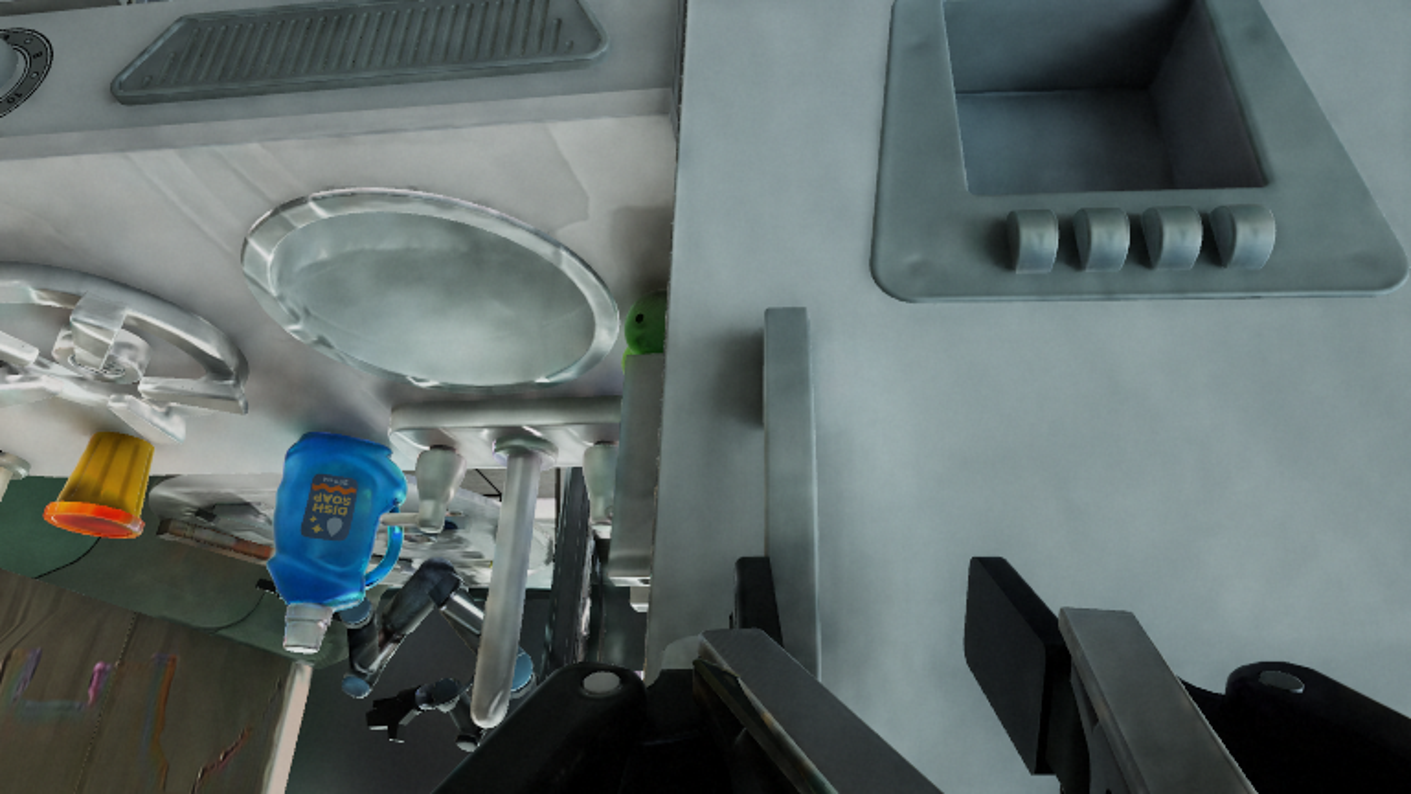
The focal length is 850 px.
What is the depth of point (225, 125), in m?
0.31
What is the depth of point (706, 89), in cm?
27.1
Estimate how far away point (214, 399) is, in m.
0.43
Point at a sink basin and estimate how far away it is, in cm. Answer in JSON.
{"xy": [410, 276], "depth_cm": 45.0}
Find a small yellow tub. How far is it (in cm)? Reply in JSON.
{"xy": [103, 467], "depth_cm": 52.0}
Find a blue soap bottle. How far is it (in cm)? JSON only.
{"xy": [329, 521], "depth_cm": 49.8}
